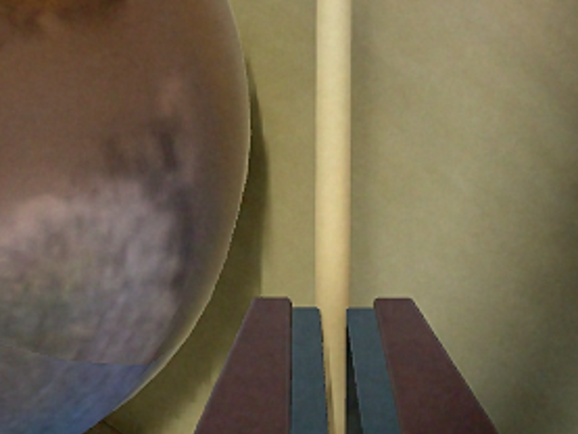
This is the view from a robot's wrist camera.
Please report the distance between the lens and pixel (487, 82). Approximately 354 mm
what is distance of pixel (503, 9) to the camera Approximately 347 mm
What is the distance between the camera and pixel (232, 332)? Approximately 385 mm
Tell me: pixel (111, 153) or pixel (355, 21), which is nearer the camera? Pixel (111, 153)
Let me know the depth of pixel (178, 136). Approximately 252 mm
i need the depth for pixel (541, 115) Approximately 357 mm
How far is pixel (541, 115) to pixel (178, 136)? Approximately 132 mm
